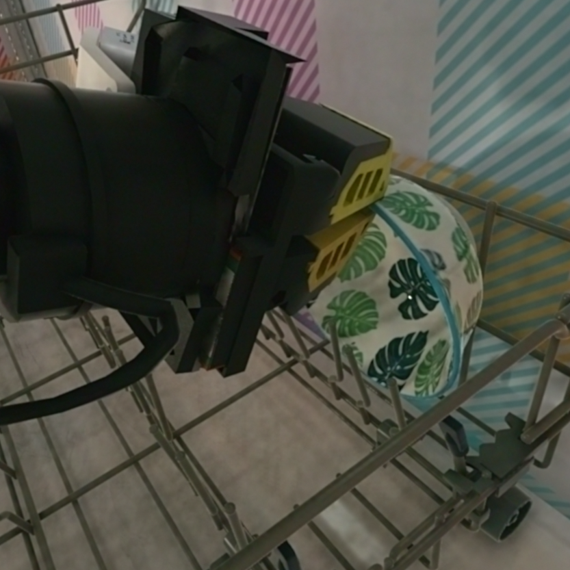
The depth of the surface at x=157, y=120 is 0.122 m.
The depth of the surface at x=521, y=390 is 0.307 m.
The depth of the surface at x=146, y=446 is 0.348 m.
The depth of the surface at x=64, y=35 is 0.669 m.
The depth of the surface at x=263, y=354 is 0.413 m.
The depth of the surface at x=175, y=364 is 0.153 m.
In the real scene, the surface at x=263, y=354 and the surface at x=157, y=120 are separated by 0.308 m, point to point.
